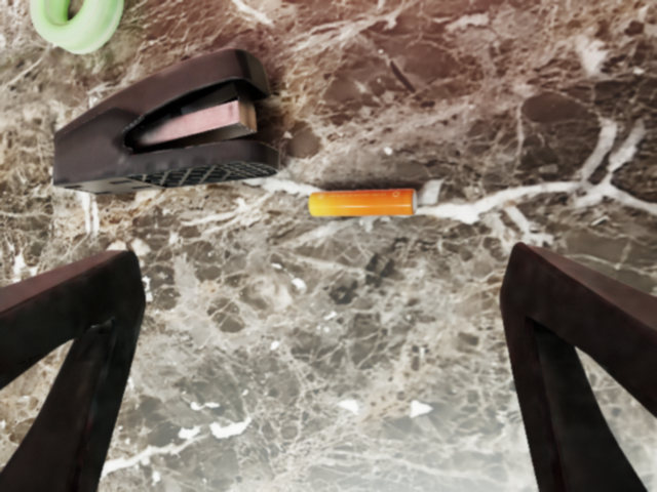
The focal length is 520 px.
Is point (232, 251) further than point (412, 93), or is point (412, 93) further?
point (232, 251)

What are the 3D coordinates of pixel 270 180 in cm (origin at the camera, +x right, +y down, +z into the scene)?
(-2.6, -2.9, 22.9)

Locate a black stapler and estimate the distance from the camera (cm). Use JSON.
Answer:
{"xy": [131, 145], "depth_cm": 22.8}

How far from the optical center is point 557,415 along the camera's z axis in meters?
0.089

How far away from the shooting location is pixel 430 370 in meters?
0.200

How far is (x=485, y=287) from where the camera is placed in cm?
19.4

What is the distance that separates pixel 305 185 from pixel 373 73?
0.054 meters

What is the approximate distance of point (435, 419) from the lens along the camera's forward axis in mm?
198

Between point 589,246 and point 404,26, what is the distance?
111mm

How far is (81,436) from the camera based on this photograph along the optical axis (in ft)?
0.288

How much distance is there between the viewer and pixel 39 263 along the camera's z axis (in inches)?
10.88

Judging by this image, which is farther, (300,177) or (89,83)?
(89,83)

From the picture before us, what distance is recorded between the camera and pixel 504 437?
0.189m

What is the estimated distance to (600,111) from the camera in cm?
18.3

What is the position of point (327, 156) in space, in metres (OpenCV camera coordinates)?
(0.000, -0.038, 0.220)

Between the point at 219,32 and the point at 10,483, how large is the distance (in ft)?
0.692

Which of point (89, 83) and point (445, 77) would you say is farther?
point (89, 83)

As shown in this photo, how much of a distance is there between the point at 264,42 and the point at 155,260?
113 millimetres
